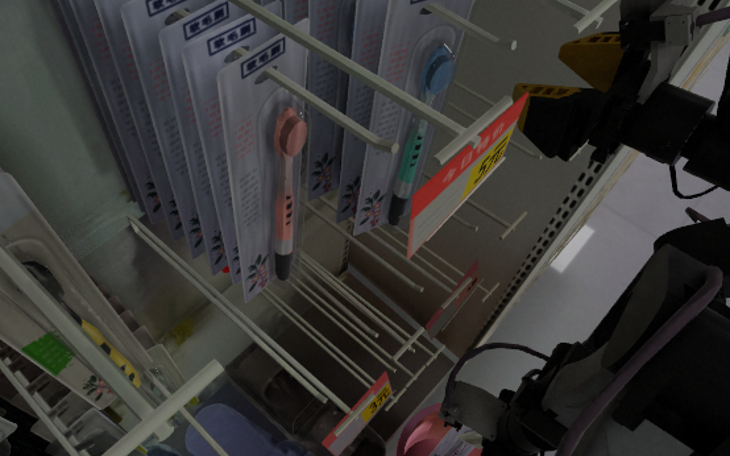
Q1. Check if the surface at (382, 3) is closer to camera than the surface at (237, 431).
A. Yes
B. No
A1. A.

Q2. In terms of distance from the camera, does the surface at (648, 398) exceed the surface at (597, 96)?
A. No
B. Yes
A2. A.

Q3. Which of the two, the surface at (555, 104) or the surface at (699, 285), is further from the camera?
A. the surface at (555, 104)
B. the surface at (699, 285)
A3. A.

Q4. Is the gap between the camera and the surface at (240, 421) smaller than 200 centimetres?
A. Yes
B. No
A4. A.

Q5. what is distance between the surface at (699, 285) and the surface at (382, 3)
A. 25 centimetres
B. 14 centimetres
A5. A.

